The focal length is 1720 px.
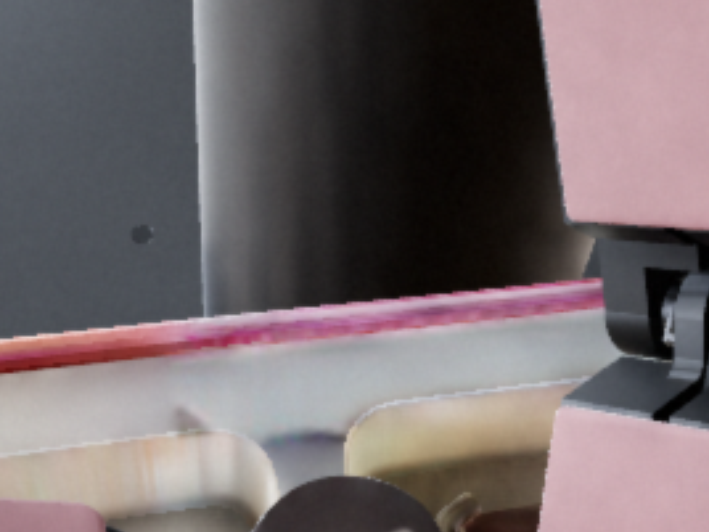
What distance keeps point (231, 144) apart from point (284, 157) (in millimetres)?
35

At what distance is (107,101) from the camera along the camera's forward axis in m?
1.05

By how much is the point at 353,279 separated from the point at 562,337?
418 millimetres

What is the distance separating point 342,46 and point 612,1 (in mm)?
363

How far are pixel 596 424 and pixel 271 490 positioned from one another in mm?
50

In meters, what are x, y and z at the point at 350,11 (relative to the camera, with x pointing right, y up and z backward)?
(-0.001, 0.074, -0.503)

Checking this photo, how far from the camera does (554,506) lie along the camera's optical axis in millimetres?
170

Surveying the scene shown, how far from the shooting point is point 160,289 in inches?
38.89

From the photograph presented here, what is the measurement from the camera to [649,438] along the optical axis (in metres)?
0.16

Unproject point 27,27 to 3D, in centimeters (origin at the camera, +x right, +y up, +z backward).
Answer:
(-20.2, 14.7, -107.5)

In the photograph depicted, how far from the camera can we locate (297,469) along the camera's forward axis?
203 millimetres

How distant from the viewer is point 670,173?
0.523ft

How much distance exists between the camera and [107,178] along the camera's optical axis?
1.02 metres

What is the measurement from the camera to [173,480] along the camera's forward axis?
0.703 feet

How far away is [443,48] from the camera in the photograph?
0.51 metres

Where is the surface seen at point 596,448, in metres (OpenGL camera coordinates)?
(0.024, -0.018, -0.167)

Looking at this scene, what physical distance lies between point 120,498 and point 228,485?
0.53 inches
